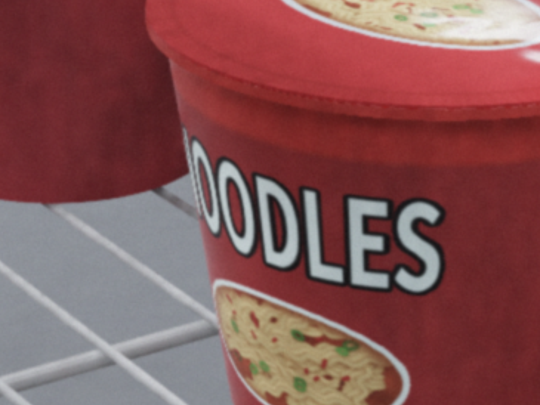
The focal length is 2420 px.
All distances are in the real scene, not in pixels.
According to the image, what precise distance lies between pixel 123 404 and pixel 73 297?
17.4cm

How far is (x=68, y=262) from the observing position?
188.1cm

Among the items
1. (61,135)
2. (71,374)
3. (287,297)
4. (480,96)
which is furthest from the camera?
(61,135)

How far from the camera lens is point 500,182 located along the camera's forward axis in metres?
0.376

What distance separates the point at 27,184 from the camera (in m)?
0.508

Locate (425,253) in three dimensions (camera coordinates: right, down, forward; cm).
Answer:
(2.4, 0.8, 38.2)

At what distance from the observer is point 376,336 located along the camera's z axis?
391mm

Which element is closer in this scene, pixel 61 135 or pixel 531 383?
pixel 531 383

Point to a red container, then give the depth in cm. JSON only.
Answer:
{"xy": [441, 241], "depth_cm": 38.0}

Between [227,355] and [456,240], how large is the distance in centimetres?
6.0

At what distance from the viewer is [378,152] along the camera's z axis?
0.373m

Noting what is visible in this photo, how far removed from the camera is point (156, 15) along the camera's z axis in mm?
401

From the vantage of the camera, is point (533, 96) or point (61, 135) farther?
point (61, 135)

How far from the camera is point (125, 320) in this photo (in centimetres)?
178.9

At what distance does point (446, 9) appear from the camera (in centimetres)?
40.1

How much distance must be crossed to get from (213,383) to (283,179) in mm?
1323

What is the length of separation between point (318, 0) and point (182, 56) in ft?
0.105

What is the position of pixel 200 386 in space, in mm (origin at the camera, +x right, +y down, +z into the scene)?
(-49, 129, 1695)
